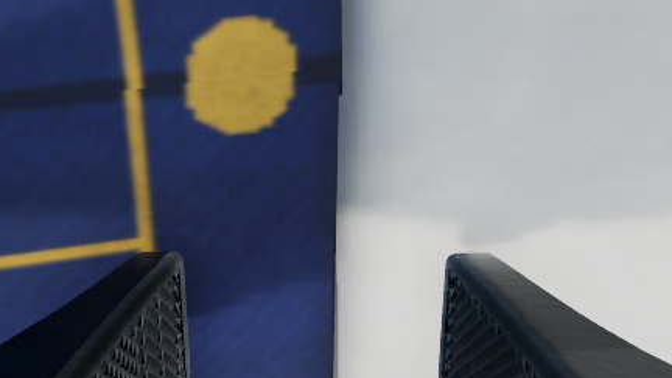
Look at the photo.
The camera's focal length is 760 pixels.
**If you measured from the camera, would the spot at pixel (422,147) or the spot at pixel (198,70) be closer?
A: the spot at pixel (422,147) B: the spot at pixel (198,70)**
B: the spot at pixel (198,70)

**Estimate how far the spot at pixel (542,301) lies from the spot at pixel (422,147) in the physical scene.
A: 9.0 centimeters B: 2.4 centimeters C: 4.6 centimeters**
C: 4.6 centimeters

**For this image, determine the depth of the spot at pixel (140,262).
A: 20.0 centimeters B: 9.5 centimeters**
B: 9.5 centimeters

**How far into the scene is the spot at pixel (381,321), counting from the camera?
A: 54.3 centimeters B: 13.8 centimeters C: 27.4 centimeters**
B: 13.8 centimeters

